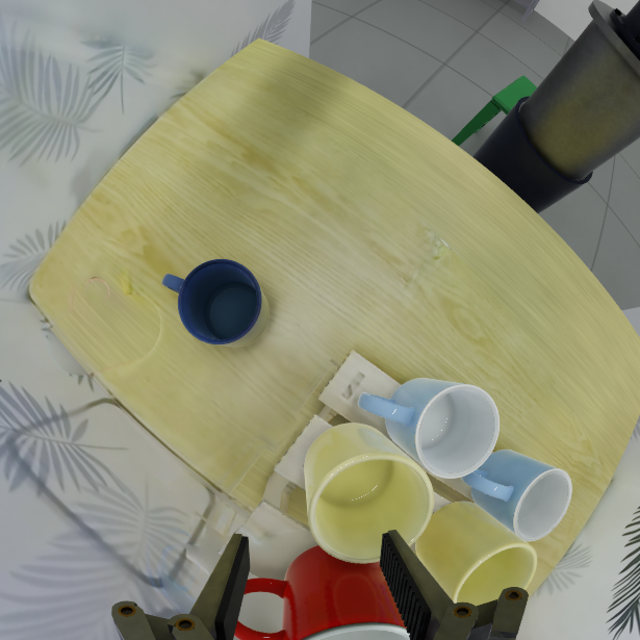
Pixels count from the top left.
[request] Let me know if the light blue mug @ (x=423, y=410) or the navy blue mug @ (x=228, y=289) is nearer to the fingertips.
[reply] The light blue mug.
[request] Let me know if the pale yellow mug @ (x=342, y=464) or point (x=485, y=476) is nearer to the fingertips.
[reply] The pale yellow mug @ (x=342, y=464).
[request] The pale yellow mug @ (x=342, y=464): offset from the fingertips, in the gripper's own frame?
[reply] 0.7 inches right, 1.4 inches up, 1.3 inches forward.
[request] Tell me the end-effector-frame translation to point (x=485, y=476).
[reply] 7.8 inches right, 1.6 inches down, 6.4 inches forward.
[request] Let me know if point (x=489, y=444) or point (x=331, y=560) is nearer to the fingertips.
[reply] Point (x=331, y=560).
